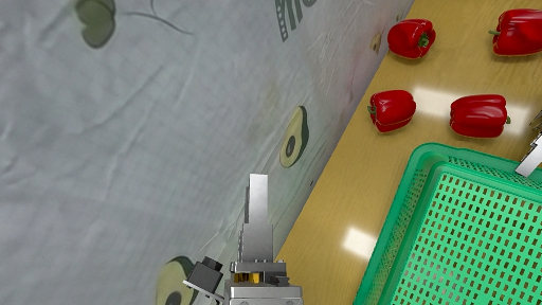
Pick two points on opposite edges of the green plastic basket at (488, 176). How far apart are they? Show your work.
True span ≈ 22.3 cm
Edge pixels: (447, 145), (447, 300)
Span in the image = 300 - 145 = 155 px
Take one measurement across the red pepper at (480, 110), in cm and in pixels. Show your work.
True span ≈ 7.2 cm
Edge pixels: (480, 94), (480, 138)
Span in the image = 138 - 94 = 44 px
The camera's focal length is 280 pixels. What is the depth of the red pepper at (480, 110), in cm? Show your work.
Depth = focal length * true span / span in the image = 280 * 7.2 / 44 = 45.8 cm
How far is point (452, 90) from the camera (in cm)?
55.2
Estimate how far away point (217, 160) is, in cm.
31.9
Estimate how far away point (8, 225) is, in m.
0.168
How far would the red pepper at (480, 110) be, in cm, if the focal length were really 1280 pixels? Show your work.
Depth = focal length * true span / span in the image = 1280 * 7.2 / 44 = 209.5 cm
